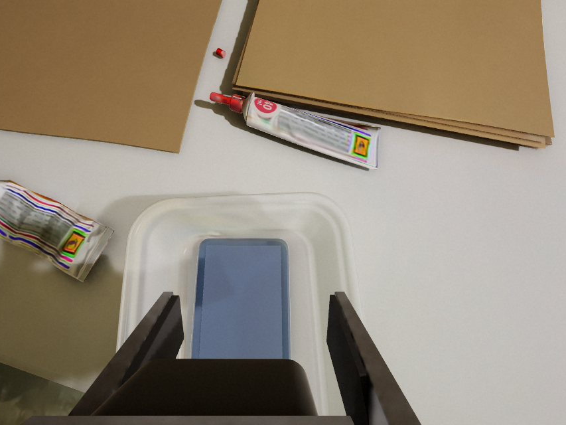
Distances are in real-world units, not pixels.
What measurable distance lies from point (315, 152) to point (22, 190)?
22.8 centimetres

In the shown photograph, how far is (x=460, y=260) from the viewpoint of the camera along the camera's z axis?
202mm

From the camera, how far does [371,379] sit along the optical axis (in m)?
0.075

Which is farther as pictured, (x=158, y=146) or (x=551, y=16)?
(x=551, y=16)

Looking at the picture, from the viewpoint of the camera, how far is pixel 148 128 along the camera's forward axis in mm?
212

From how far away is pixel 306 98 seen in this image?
21.8 cm

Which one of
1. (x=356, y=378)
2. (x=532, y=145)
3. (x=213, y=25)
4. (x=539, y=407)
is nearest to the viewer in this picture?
(x=356, y=378)

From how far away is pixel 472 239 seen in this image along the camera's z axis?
20.7 centimetres

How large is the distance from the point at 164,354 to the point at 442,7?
0.336 m

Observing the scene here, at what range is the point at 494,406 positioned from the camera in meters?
0.178

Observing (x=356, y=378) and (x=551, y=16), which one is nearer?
(x=356, y=378)

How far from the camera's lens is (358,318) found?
9.9 centimetres

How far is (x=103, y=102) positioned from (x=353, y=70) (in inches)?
8.31

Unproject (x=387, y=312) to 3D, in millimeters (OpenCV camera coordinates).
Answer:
(71, 69, 189)

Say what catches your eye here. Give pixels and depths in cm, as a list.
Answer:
- flat brown cardboard (536, 138): 21.8 cm
- blue rectangular slab (251, 271): 18.1 cm
- white glue tube (50, 239): 18.5 cm

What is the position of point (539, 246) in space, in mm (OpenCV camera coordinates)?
(189, 25, 209)

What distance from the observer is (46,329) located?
17.1 centimetres

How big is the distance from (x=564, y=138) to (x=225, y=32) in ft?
1.012
